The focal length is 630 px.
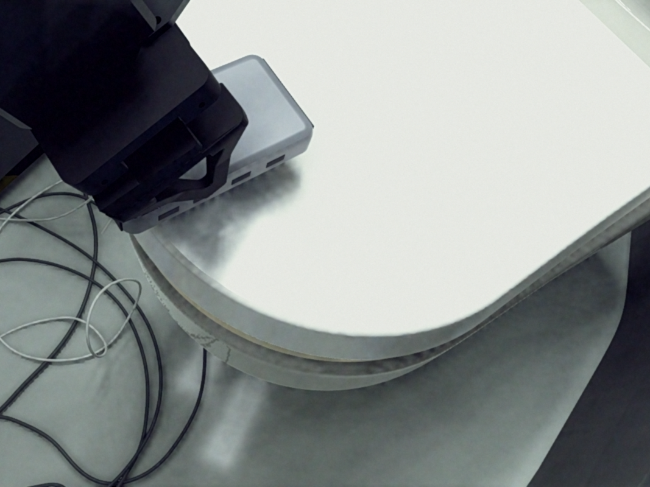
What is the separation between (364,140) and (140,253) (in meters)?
0.17

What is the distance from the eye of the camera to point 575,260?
476 mm

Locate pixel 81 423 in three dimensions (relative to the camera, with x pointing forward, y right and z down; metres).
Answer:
(0.722, -0.282, 0.209)

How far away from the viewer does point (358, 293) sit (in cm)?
35.6

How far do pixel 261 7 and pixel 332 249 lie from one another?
18.7cm

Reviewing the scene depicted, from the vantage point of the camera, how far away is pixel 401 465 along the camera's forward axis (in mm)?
757

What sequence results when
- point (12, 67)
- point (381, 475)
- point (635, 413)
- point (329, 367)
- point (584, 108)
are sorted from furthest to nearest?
1. point (381, 475)
2. point (635, 413)
3. point (584, 108)
4. point (329, 367)
5. point (12, 67)

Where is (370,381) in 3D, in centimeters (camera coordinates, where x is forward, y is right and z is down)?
(45.5, 3.3, 10.0)

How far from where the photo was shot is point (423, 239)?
1.244 feet

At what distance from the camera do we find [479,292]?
37.3cm

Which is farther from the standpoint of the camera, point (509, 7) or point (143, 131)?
point (509, 7)

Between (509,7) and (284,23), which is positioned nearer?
(284,23)

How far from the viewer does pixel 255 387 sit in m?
0.77

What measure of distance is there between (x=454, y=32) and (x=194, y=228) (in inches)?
9.66

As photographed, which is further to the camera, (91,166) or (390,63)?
(390,63)

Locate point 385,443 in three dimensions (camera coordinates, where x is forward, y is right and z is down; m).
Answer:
(0.765, 0.073, 0.241)

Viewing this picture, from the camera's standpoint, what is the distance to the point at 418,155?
405 mm

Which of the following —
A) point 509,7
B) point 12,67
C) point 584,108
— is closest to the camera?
point 12,67

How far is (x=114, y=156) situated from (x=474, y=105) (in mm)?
284

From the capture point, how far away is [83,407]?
0.73 m

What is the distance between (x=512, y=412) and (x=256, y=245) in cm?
56.8

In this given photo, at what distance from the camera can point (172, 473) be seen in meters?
0.71

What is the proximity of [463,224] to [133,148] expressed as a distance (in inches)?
9.00
